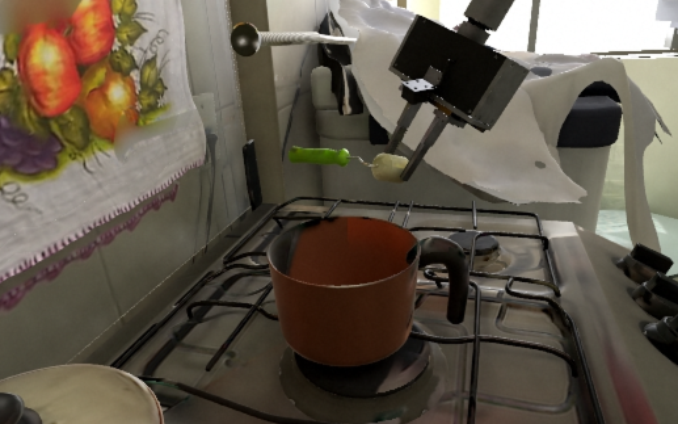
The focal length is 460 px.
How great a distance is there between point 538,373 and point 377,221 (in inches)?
8.45

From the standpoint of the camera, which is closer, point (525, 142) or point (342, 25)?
point (525, 142)

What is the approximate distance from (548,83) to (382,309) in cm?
67.6

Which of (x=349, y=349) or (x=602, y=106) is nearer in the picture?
(x=349, y=349)

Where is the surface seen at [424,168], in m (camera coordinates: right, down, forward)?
(0.180, -0.092, 0.982)

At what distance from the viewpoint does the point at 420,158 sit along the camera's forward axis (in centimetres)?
59.7

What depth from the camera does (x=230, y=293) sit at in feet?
2.00

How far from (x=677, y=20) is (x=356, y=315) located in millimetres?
1144

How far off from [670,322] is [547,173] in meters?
0.31

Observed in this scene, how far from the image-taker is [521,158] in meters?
0.77

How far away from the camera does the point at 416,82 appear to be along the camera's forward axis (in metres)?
0.56

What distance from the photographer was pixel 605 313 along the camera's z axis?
526 millimetres

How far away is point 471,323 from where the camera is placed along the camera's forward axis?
0.53 m

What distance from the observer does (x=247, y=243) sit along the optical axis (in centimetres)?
73.0

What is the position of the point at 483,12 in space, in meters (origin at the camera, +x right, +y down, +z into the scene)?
(0.162, -0.225, 0.525)

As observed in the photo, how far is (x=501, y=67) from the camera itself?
1.638 feet

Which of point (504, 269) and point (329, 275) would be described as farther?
point (504, 269)
